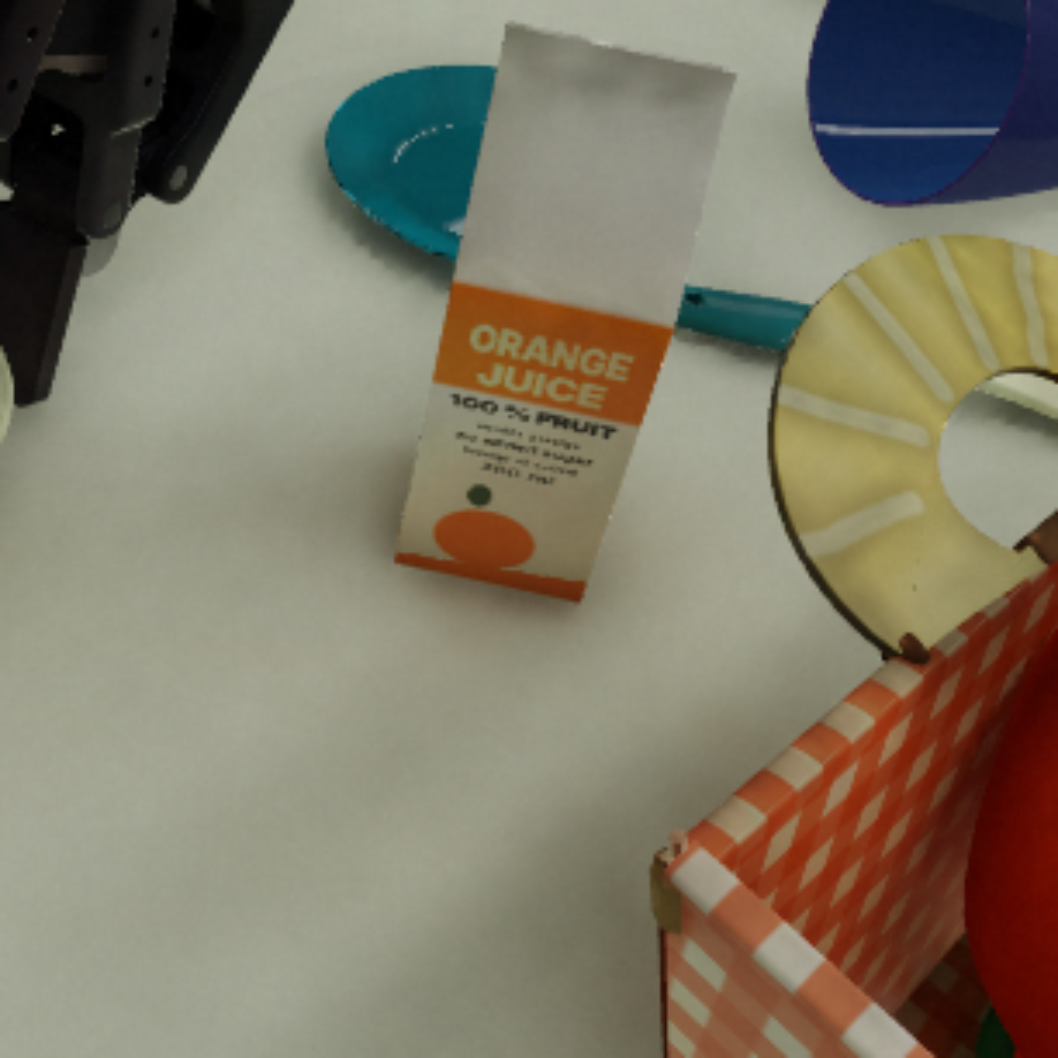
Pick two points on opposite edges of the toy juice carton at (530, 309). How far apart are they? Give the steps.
True span ~ 3.8 cm
Endpoints: (449, 292), (670, 339)
Span in pixels = sqrt((670 - 449)**2 + (339 - 292)**2) = 226 px
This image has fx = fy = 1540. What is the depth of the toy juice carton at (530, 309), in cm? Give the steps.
Distance = focal length * true span / span in pixels = 1540 * 3.8 / 226 = 25.9 cm
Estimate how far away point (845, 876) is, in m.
0.187
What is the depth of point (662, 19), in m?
0.502
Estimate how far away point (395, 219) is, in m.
0.386
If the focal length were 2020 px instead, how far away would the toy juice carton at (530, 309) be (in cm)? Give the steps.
Distance = focal length * true span / span in pixels = 2020 * 3.8 / 226 = 34.0 cm
